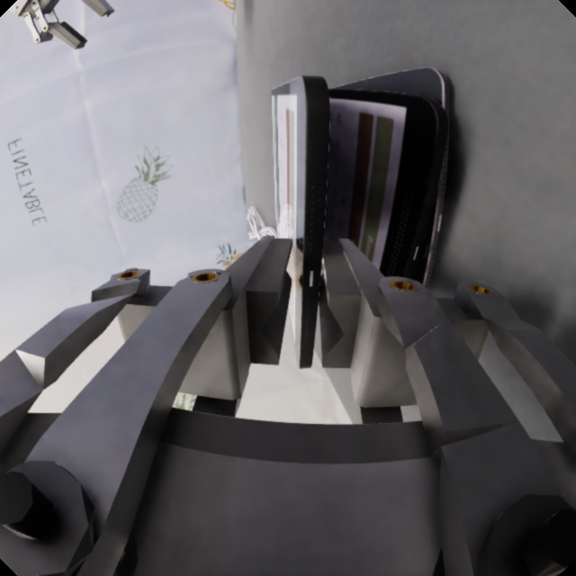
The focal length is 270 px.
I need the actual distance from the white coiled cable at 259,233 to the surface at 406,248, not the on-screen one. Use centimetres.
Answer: 33 cm
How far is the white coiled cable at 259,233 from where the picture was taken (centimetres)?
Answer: 42 cm
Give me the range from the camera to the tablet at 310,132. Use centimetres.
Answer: 6 cm
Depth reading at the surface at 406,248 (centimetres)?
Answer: 11 cm
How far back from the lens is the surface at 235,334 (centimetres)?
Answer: 5 cm
